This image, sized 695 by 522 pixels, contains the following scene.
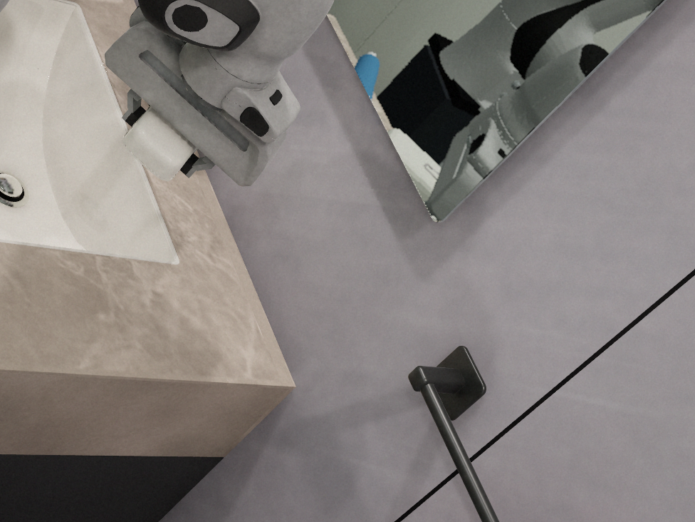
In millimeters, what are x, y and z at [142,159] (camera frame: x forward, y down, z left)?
(1422, -103, 208)

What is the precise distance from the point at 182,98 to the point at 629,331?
1.643 ft

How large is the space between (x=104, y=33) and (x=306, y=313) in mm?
507

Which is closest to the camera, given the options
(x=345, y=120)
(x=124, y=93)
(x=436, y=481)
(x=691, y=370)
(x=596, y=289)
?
(x=691, y=370)

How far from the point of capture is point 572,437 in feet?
4.383

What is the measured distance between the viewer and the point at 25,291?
1448 millimetres

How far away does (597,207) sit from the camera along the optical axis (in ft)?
4.414

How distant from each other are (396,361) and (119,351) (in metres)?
0.296

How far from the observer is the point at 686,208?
1.274 meters

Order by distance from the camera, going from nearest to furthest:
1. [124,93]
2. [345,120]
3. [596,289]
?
[596,289] < [345,120] < [124,93]

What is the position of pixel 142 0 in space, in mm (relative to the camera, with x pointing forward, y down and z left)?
(1275, -237, 187)

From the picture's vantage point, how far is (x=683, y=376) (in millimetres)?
1257

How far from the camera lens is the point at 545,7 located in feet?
4.577

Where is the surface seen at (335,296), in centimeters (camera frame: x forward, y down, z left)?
(159.3, 4.0, 1.3)

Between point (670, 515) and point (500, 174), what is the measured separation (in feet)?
1.281

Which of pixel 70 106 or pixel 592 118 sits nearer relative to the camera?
pixel 592 118

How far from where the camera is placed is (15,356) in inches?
54.35

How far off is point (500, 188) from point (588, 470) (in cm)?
30.3

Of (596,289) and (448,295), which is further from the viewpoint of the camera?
(448,295)

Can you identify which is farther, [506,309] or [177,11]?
[506,309]

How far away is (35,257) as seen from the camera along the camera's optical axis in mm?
1490

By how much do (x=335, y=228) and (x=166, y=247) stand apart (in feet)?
0.674

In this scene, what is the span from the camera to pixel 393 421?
1.506 m
